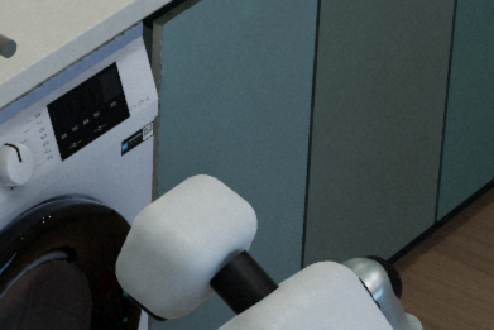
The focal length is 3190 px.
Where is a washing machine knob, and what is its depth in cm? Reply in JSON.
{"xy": [20, 159], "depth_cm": 435.2}
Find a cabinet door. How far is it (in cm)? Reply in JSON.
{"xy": [363, 57], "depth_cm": 504.1}
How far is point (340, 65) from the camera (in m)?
4.993
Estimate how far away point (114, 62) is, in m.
4.508
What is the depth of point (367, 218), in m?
5.258
